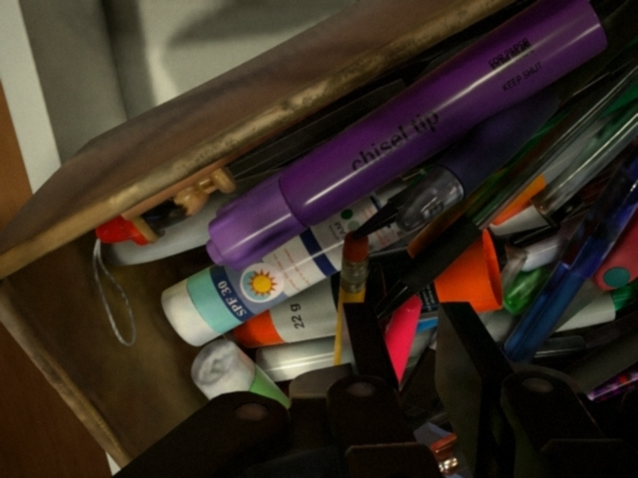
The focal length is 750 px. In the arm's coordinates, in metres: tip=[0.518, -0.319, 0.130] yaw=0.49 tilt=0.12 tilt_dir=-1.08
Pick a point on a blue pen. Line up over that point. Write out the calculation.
Blue pen: pixel (562, 282)
Where the gripper would land: (366, 226)
Offset right in the picture ≈ 0.067 m
Offset up in the picture ≈ -0.022 m
Picture right, in the arm's axes = (cos(yaw), sin(yaw)) = (cos(0.49), sin(0.49)) = (0.882, 0.471)
Picture up, in the arm's axes = (-sin(yaw), cos(yaw)) = (-0.471, 0.882)
Move = offset right · picture right + offset up · picture up = 0.067 · (0.882, 0.471) + (-0.022) · (-0.471, 0.882) = (0.069, 0.012) m
New position = tip + move = (0.518, -0.319) + (0.069, 0.012) = (0.587, -0.307) m
Length of the move = √(0.069² + 0.012²) = 0.070 m
Lined up before the move (within 0.02 m)? 0.070 ≥ 0.02, so no
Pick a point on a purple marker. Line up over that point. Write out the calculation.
Purple marker: pixel (414, 124)
Where the gripper would land: (366, 226)
Offset right in the picture ≈ 0.009 m
Offset up in the picture ≈ 0.040 m
Picture right, in the arm's axes = (cos(yaw), sin(yaw)) = (cos(0.49), sin(0.49)) = (0.882, 0.471)
Picture up, in the arm's axes = (-sin(yaw), cos(yaw)) = (-0.471, 0.882)
Move = offset right · picture right + offset up · picture up = 0.009 · (0.882, 0.471) + 0.040 · (-0.471, 0.882) = (-0.011, 0.040) m
New position = tip + move = (0.518, -0.319) + (-0.011, 0.040) = (0.507, -0.279) m
Length of the move = √((-0.011)² + 0.040²) = 0.041 m
Lined up before the move (within 0.02 m)? 0.041 ≥ 0.02, so no
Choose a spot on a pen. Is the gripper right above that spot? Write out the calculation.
Pen: pixel (589, 107)
Where the gripper would land: (366, 226)
Offset right in the picture ≈ 0.063 m
Offset up in the picture ≈ 0.039 m
Picture right, in the arm's axes = (cos(yaw), sin(yaw)) = (cos(0.49), sin(0.49)) = (0.882, 0.471)
Picture up, in the arm's axes = (-sin(yaw), cos(yaw)) = (-0.471, 0.882)
Move = offset right · picture right + offset up · picture up = 0.063 · (0.882, 0.471) + 0.039 · (-0.471, 0.882) = (0.037, 0.064) m
New position = tip + move = (0.518, -0.319) + (0.037, 0.064) = (0.555, -0.255) m
Length of the move = √(0.037² + 0.064²) = 0.074 m
Lined up (within 0.02 m)? 0.074 ≥ 0.02, so no
